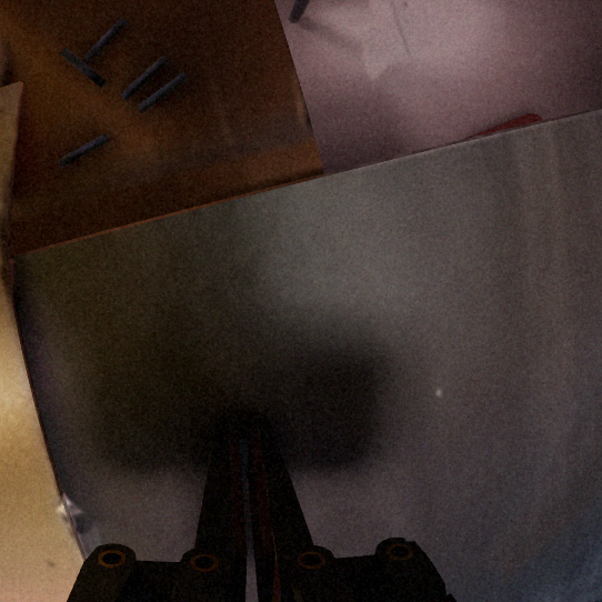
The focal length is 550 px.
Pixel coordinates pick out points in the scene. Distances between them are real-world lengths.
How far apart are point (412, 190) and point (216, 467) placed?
0.106 meters

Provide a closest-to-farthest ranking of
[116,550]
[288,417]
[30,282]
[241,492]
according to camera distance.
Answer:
[116,550] < [241,492] < [30,282] < [288,417]

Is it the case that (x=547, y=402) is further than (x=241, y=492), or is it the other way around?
(x=547, y=402)

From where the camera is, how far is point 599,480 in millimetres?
222

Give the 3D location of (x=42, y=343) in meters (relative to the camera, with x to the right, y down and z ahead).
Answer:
(-0.086, 0.016, 0.171)

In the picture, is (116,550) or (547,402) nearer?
(116,550)

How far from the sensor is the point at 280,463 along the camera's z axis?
0.523ft

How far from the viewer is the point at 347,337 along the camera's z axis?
186 millimetres

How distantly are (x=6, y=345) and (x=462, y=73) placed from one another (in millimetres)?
939

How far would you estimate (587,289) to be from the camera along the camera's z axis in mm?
197

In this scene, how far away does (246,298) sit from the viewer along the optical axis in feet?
0.582

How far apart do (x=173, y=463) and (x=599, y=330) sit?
171mm

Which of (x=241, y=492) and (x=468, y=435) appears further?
(x=468, y=435)

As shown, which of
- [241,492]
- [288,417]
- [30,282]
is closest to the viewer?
[241,492]

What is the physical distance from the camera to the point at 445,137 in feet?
3.051

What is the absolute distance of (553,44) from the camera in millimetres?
919

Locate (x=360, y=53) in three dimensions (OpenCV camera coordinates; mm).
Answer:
(111, -418, 874)

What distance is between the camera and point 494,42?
0.902 meters

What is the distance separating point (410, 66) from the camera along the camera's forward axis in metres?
0.891

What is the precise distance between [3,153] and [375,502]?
7.19 inches

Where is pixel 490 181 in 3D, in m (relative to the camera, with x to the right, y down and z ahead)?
(0.066, -0.039, 0.180)

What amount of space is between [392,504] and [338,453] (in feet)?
0.114

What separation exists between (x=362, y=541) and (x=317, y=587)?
0.116 m
